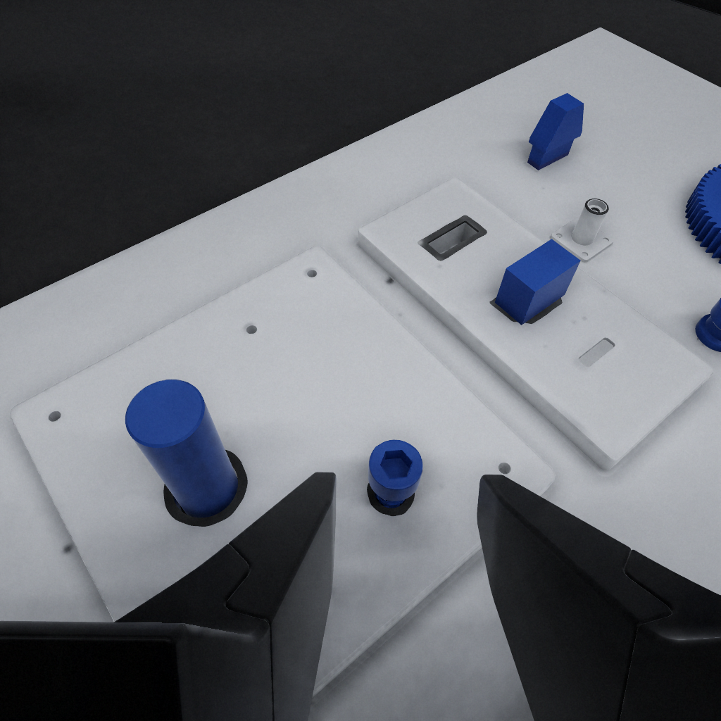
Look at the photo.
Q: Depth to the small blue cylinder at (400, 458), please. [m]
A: 0.140
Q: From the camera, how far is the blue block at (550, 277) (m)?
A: 0.172
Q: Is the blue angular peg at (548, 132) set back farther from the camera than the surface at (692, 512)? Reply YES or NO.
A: YES
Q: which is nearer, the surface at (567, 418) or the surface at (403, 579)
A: surface at (403, 579)
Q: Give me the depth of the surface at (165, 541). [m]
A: 0.142
